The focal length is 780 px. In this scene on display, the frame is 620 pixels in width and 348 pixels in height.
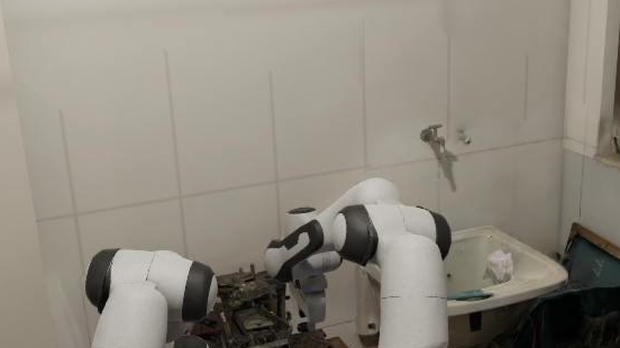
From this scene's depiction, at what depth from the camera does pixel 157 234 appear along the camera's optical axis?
2513 mm

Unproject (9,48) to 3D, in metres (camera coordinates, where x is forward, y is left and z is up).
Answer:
(2.200, 0.851, 0.355)

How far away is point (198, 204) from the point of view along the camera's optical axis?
8.330 ft

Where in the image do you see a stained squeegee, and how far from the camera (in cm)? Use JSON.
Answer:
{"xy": [300, 346], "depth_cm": 202.5}

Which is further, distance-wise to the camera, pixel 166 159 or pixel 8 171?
pixel 166 159

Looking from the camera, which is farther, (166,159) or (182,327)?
(166,159)

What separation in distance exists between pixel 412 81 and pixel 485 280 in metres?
0.819

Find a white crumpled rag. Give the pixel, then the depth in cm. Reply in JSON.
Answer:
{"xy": [497, 264], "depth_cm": 282.2}

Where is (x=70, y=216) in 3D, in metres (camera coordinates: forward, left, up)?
(2.391, 0.737, -0.129)

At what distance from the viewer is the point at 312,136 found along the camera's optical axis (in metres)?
2.628

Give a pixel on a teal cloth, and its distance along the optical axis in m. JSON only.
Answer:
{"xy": [476, 296], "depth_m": 2.432}

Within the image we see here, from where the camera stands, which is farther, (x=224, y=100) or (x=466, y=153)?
(x=466, y=153)

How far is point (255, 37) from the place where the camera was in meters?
2.462

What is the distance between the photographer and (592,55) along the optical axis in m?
2.814

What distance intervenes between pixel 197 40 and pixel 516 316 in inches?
67.97

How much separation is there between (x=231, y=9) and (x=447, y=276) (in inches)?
50.05

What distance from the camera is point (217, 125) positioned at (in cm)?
249.1

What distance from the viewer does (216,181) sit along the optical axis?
2.541 metres

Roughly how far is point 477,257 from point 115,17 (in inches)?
62.13

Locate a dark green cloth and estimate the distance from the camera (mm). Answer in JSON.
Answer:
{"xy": [552, 322], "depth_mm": 2479}

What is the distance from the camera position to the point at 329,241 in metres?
1.564
